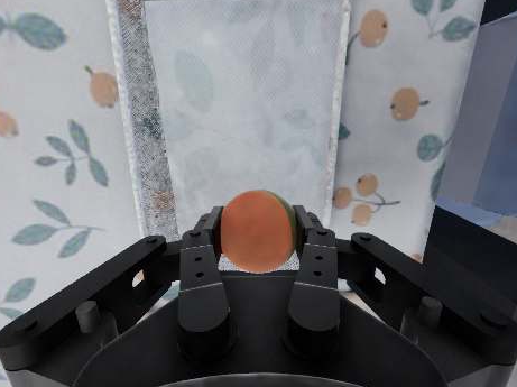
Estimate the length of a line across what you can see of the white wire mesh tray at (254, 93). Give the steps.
Physical size ≈ 15.9 cm
Edge pixels: (117, 86), (345, 67)
Size in pixels = √((345 − 117)² + (86 − 67)²) = 229 px
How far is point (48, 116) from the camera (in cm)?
19.3
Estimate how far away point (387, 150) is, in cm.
20.2
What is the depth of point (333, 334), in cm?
5.3
